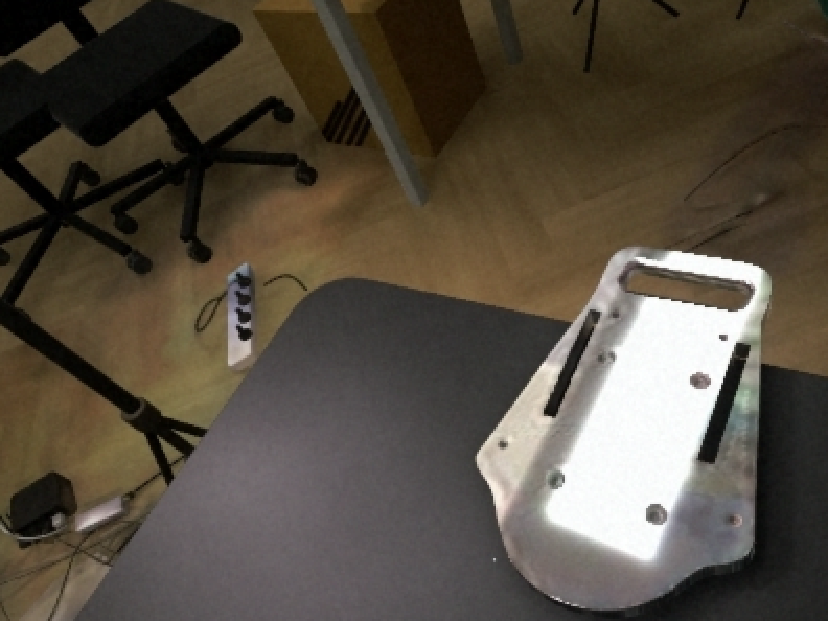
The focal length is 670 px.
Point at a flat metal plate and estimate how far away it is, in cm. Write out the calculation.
Position in the image: (613, 442)
Edges: (500, 423), (756, 441)
Size in the image = √((756 - 500)² + (441 - 423)²) = 257 px
True size ≈ 17.3 cm
Distance from the camera = focal length · true size / size in the image = 670 · 17.3 / 257 = 45.1 cm
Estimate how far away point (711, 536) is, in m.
0.404
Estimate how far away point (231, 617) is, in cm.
47.7
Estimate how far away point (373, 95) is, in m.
1.574
